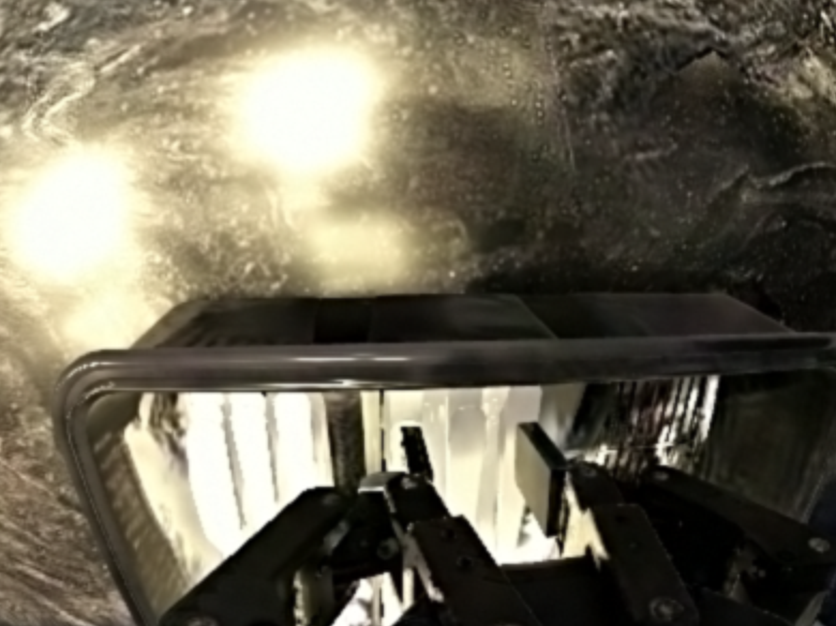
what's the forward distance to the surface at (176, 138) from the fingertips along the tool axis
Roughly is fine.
2 inches
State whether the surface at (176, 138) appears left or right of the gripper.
left
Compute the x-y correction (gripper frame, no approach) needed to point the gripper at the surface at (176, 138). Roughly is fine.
left 4 inches / up 4 inches
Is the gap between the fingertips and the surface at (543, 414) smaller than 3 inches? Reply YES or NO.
YES
